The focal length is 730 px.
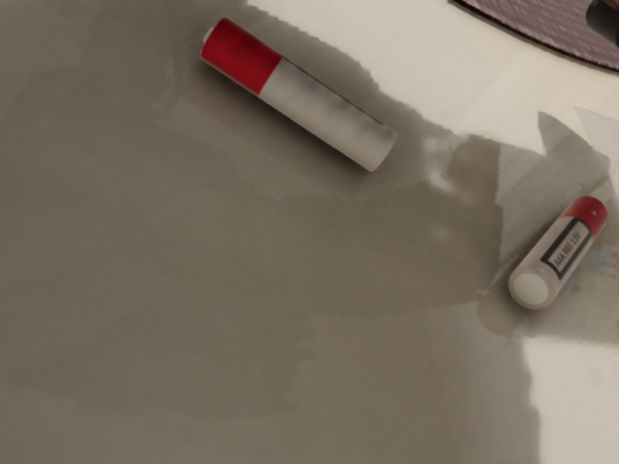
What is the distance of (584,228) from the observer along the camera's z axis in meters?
0.169

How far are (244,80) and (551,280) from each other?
0.247 feet

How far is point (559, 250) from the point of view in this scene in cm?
15.8

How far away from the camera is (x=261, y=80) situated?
0.488ft

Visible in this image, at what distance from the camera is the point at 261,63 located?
148mm

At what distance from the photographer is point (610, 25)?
0.200 m

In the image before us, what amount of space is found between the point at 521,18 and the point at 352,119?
0.129m

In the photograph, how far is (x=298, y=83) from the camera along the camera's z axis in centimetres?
14.9

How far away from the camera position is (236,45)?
0.147 m

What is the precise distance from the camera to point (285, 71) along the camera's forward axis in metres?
0.149

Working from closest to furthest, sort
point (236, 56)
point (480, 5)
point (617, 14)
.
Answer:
point (236, 56) < point (617, 14) < point (480, 5)

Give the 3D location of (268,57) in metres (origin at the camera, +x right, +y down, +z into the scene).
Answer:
(-0.008, -0.036, 0.149)

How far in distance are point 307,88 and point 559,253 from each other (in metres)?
0.065

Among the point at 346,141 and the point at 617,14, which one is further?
the point at 617,14

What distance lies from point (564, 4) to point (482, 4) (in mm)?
59

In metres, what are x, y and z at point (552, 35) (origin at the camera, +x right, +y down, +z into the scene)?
(0.086, -0.070, 0.256)

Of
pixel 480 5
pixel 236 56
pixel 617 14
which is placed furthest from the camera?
pixel 480 5

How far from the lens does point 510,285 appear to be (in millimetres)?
155

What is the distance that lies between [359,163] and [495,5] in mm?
122

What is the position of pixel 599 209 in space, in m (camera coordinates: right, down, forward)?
(0.071, -0.006, 0.178)

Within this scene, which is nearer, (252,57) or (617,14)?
(252,57)

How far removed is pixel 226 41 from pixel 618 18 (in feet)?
0.377
